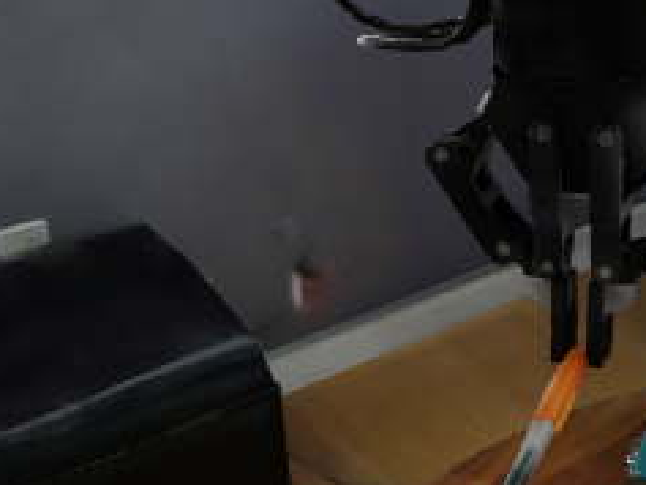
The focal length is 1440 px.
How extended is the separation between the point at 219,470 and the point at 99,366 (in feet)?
0.696

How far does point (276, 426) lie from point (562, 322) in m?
1.349

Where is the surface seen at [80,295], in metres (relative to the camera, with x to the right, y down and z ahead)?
(-0.336, 0.073, 1.999)

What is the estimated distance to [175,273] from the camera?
2038mm

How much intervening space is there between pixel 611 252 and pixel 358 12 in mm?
209

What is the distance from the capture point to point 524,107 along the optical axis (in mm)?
579

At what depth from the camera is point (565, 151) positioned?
22.76 inches

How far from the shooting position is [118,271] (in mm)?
2053

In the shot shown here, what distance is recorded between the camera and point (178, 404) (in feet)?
5.996

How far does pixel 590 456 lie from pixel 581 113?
242 mm

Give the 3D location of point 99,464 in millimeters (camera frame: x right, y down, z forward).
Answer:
(-277, 275, 1793)

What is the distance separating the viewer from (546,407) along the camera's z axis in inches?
22.58

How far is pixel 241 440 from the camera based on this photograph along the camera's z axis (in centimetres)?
190.0

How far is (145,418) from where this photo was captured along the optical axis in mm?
1809

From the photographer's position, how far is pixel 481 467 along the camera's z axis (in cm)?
75.0

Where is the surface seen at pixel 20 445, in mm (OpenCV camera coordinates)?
(-364, 244, 1741)
